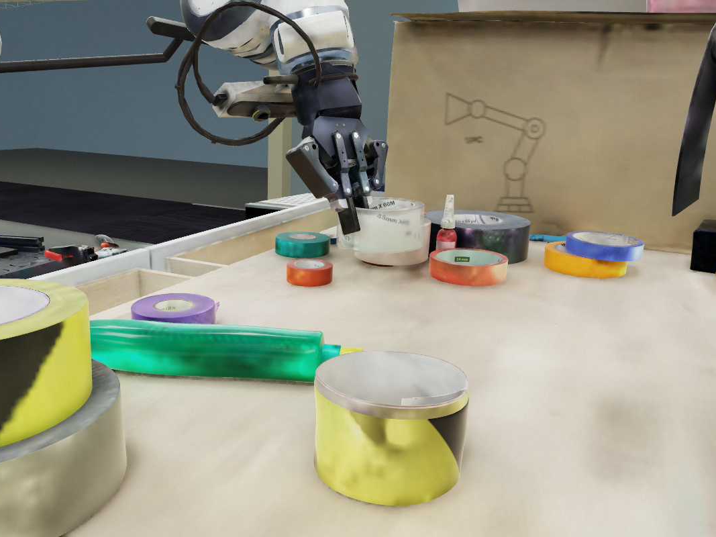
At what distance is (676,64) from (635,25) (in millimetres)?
79

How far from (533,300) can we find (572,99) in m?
0.41

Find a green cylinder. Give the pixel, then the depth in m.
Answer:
(241, 357), 0.462 m

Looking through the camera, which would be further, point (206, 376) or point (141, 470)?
point (206, 376)

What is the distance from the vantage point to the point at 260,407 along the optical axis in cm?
43.3

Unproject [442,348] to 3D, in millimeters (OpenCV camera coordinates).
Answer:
(72, 68, 546)

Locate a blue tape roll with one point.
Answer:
(621, 252)

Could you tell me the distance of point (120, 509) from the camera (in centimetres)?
32.4

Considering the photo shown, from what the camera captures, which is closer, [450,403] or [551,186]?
[450,403]

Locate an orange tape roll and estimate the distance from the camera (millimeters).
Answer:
(563, 260), 797 millimeters

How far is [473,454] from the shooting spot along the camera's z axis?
0.38m

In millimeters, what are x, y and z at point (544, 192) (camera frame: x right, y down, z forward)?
(292, -119, 997)

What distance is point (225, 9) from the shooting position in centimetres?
61.7

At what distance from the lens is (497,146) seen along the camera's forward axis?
3.321 ft

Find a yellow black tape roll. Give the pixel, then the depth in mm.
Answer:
[410,429], 318 mm

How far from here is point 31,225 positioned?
1370mm

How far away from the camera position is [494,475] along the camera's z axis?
0.36 m

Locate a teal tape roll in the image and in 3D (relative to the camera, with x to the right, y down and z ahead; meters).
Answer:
(296, 247), at (-0.079, -0.027, 0.832)

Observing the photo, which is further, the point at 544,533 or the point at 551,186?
the point at 551,186

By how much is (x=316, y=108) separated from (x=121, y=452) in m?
0.41

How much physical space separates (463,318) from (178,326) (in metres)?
0.27

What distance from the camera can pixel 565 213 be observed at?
3.253ft
